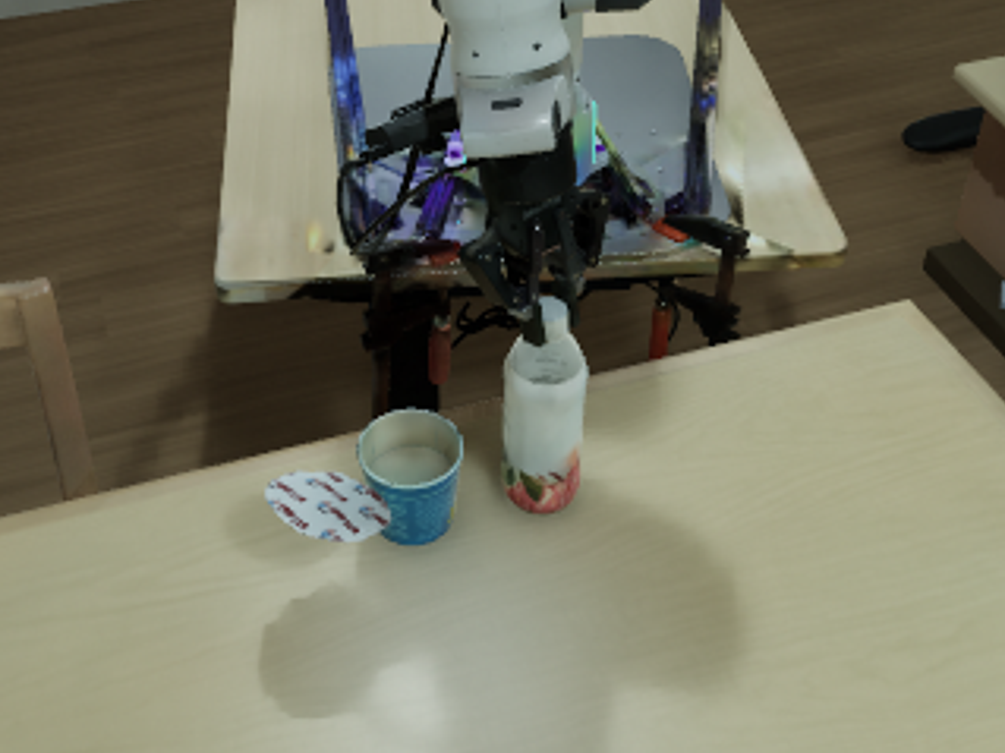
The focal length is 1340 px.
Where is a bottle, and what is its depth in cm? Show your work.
Position in the image: (552, 486)
Endpoints: (504, 422), (582, 424)
Span in the image = √((582 − 504)² + (424 − 422)²) = 78 px
Actual span ≈ 6.3 cm
Depth = focal length × actual span / span in the image = 1340 × 6.3 / 78 = 108.2 cm
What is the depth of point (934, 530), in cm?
112.6
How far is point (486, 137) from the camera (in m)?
0.908
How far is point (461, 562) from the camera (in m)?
1.110
